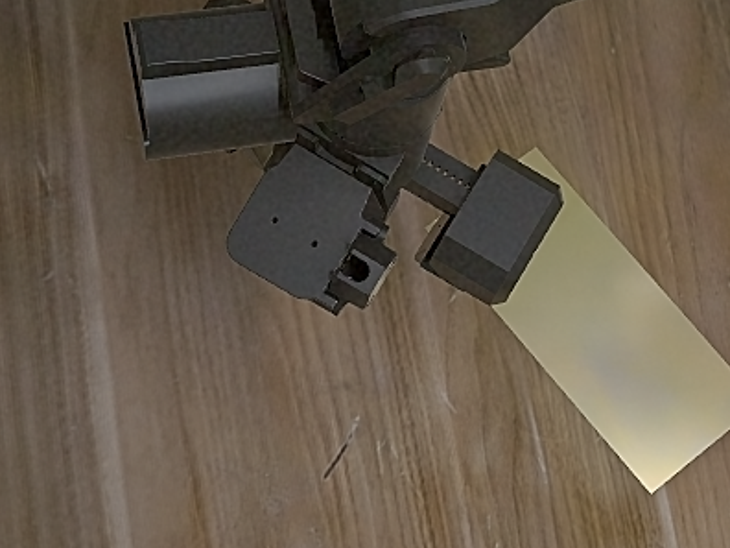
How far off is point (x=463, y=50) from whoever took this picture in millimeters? 731
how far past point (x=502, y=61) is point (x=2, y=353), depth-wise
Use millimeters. 284
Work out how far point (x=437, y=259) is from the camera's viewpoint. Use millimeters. 887
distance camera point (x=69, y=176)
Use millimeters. 1110
